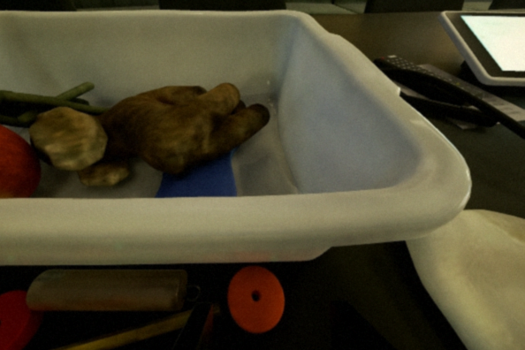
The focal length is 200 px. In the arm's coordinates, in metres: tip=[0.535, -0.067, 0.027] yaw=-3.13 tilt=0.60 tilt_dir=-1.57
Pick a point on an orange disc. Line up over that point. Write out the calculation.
Orange disc: at (270, 292)
Going straight down, the gripper lands at: (263, 330)
Offset right in the image ≈ 0.006 m
Offset up in the image ≈ 0.019 m
Image right, in the arm's axes = (cos(yaw), sin(yaw)) = (cos(-3.13), sin(-3.13)) = (-1.000, -0.012)
Image up, in the arm's axes = (-sin(yaw), cos(yaw)) = (0.012, -1.000)
Move = offset right × image right + offset up × image up = 0.006 × (-1.000, -0.012) + 0.019 × (0.012, -1.000) = (-0.006, -0.019) m
Goal = tip + move = (0.535, -0.067) + (-0.006, -0.019) = (0.529, -0.086) m
Length of the move = √((-0.006)² + (-0.019)²) = 0.01992 m
Lined up already (within 0.02 m)? 0.01992 < 0.02, so yes
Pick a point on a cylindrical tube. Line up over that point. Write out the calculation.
Cylindrical tube: at (135, 294)
Going straight down, the gripper lands at: (263, 330)
Offset right in the image ≈ -0.072 m
Offset up in the image ≈ 0.016 m
Image right, in the arm's axes = (cos(yaw), sin(yaw)) = (cos(-3.13), sin(-3.13)) = (-1.000, -0.012)
Image up, in the arm's axes = (-sin(yaw), cos(yaw)) = (0.012, -1.000)
Move = offset right × image right + offset up × image up = -0.072 × (-1.000, -0.012) + 0.016 × (0.012, -1.000) = (0.072, -0.015) m
Goal = tip + move = (0.535, -0.067) + (0.072, -0.015) = (0.607, -0.082) m
Length of the move = √(0.072² + (-0.015)²) = 0.074 m
Lined up already (within 0.02 m)? 0.074 ≥ 0.02, so no
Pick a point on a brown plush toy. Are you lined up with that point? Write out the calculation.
Brown plush toy: at (206, 122)
Going straight down, the gripper lands at: (263, 330)
Offset right in the image ≈ -0.040 m
Offset up in the image ≈ 0.123 m
Image right, in the arm's axes = (cos(yaw), sin(yaw)) = (cos(-3.13), sin(-3.13)) = (-1.000, -0.012)
Image up, in the arm's axes = (-sin(yaw), cos(yaw)) = (0.012, -1.000)
Move = offset right × image right + offset up × image up = -0.040 × (-1.000, -0.012) + 0.123 × (0.012, -1.000) = (0.041, -0.123) m
Goal = tip + move = (0.535, -0.067) + (0.041, -0.123) = (0.576, -0.190) m
Length of the move = √(0.041² + (-0.123)²) = 0.130 m
Lined up (within 0.02 m)? 0.130 ≥ 0.02, so no
